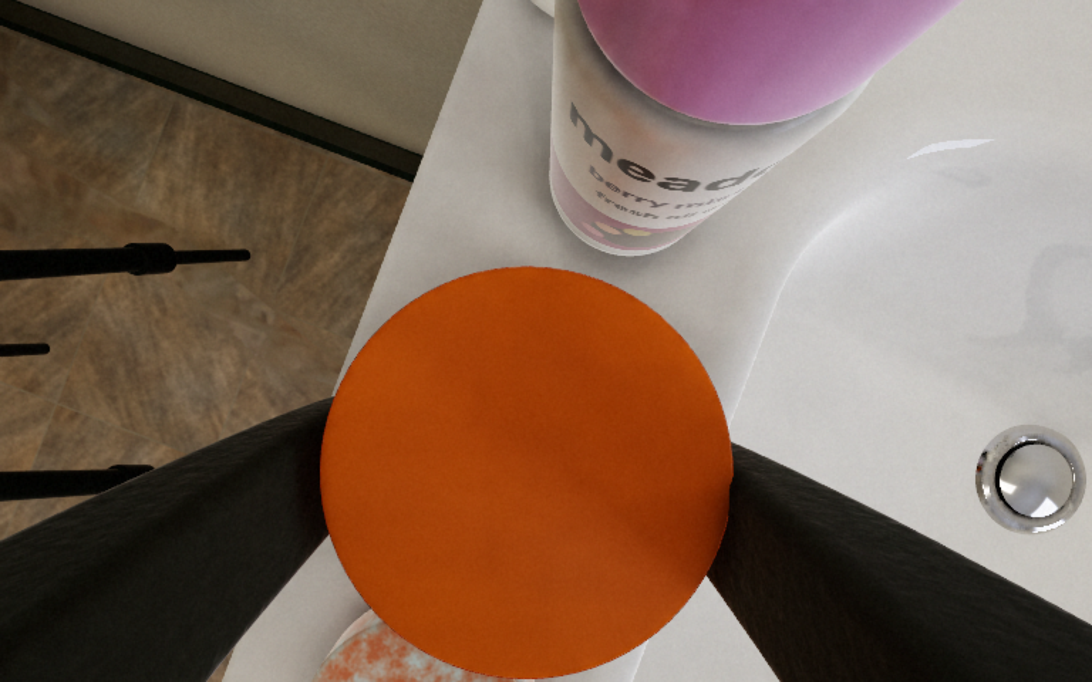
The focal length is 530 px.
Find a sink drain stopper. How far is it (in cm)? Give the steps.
Pixel: (1032, 475)
Opposite edges: (1014, 449), (1055, 511)
Span in the image = sqrt((1055 - 1014)^2 + (511 - 449)^2) = 74 px
Real span ≈ 3.7 cm
Depth = focal length * real span / span in the image = 530 * 3.7 / 74 = 26.5 cm
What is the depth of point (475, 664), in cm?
7.4
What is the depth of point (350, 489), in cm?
7.4
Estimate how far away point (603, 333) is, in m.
0.07
